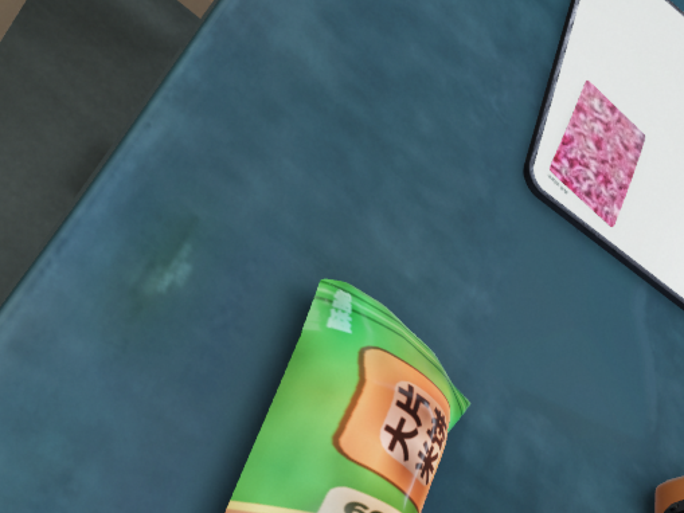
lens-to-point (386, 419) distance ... 0.528m
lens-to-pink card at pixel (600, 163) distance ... 0.736m
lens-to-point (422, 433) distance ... 0.538m
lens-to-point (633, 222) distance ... 0.737m
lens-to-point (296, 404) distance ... 0.528m
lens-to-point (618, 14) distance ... 0.803m
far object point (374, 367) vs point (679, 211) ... Point (679, 211)
